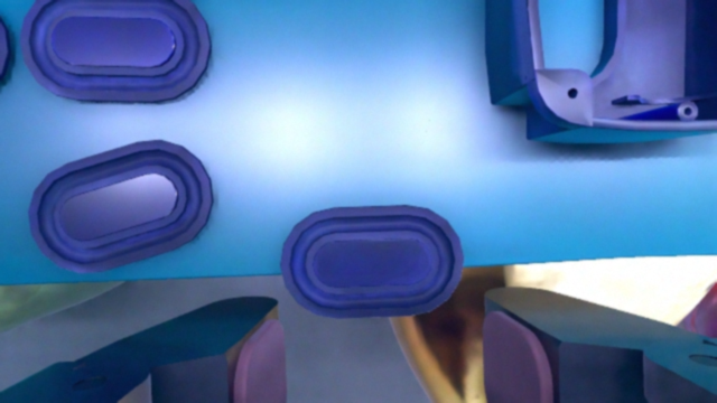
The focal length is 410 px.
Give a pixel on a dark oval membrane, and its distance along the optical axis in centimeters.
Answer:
[81,226], 11.2 centimeters

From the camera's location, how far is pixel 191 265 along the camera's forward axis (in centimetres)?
11.7

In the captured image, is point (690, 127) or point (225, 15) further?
point (225, 15)

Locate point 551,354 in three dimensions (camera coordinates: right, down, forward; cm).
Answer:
(3.9, 3.1, 8.4)

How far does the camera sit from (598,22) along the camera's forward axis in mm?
116

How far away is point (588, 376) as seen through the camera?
3.12 inches

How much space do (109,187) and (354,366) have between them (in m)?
0.84

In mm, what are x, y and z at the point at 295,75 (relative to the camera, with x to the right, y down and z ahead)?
(-18, -35, 115)

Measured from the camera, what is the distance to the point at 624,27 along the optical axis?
109mm

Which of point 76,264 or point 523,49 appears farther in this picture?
point 76,264

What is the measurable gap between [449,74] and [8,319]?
0.59 metres

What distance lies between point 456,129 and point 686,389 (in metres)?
0.08

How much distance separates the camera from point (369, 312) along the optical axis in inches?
4.55

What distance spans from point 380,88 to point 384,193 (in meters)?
0.03

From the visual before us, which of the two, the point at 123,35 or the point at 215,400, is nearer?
the point at 215,400

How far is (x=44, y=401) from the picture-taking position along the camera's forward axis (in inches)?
2.40

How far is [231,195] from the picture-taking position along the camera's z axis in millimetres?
116

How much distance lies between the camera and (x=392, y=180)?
0.12 meters
